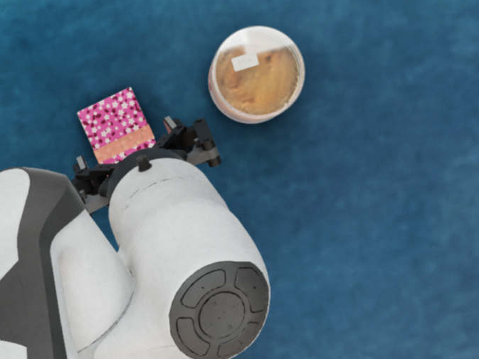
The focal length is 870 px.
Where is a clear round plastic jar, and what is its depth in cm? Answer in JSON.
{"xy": [265, 79], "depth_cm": 82.3}
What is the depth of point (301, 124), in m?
0.873
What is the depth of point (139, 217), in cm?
62.7
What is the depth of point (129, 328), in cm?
56.7
